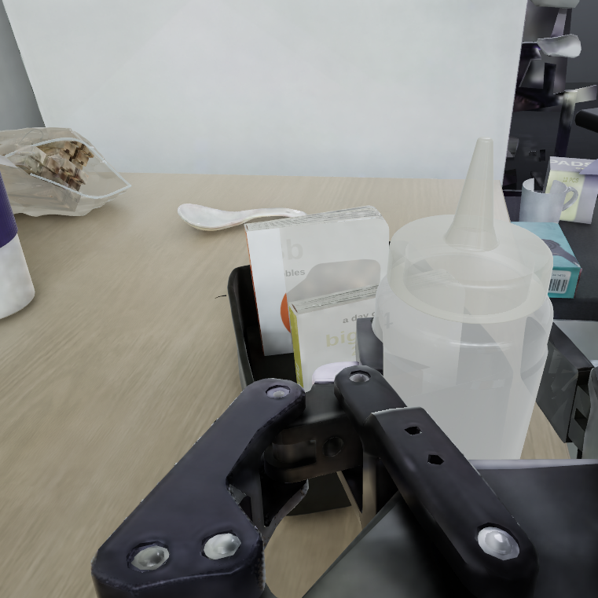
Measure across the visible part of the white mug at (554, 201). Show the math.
True size ≈ 9.2 cm
Edge pixels: (521, 199), (574, 203)
Size in the image = sqrt((574 - 521)^2 + (203 - 199)^2) = 53 px
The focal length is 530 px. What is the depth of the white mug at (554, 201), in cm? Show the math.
Depth = focal length * true size / size in the image = 530 * 9.2 / 53 = 92.0 cm
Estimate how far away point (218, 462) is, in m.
0.095
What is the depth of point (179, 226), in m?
0.605
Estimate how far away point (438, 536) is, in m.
0.076
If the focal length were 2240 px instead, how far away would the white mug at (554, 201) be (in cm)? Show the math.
Depth = focal length * true size / size in the image = 2240 * 9.2 / 53 = 388.8 cm
